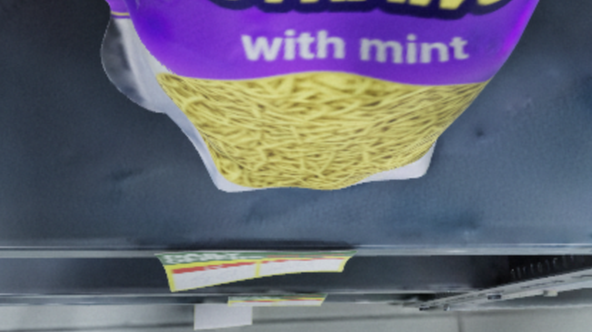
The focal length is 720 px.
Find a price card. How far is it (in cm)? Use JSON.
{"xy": [187, 274], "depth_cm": 37.4}
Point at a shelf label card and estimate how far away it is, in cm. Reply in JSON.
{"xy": [300, 301], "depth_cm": 74.6}
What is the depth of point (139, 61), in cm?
27.3
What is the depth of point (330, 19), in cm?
20.7
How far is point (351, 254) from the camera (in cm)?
34.8
